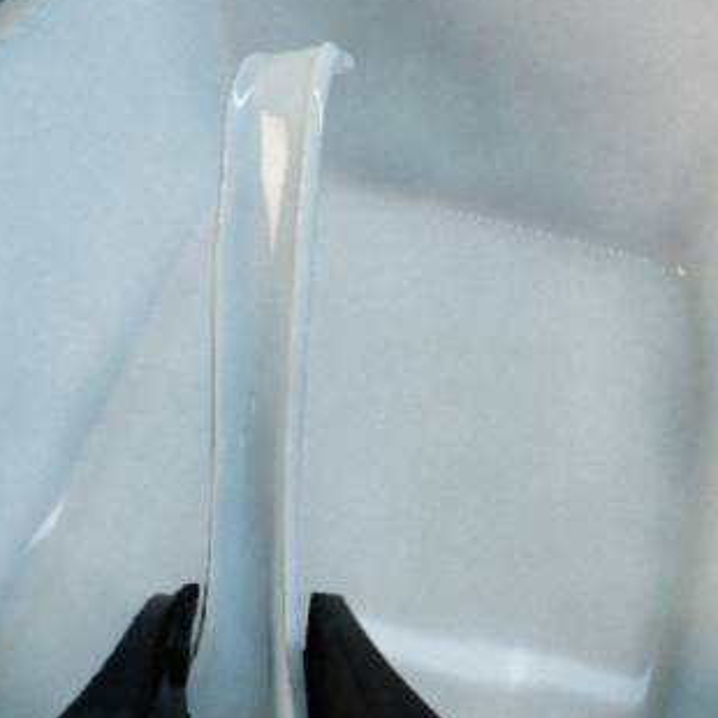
Range to the spot at (517,126) in inches? -> The spot at (517,126) has a depth from the camera of 7.1 in.
Range to the spot at (130,100) in inches? -> The spot at (130,100) has a depth from the camera of 6.0 in.
Range to the spot at (714,638) in inches? -> The spot at (714,638) has a depth from the camera of 5.0 in.
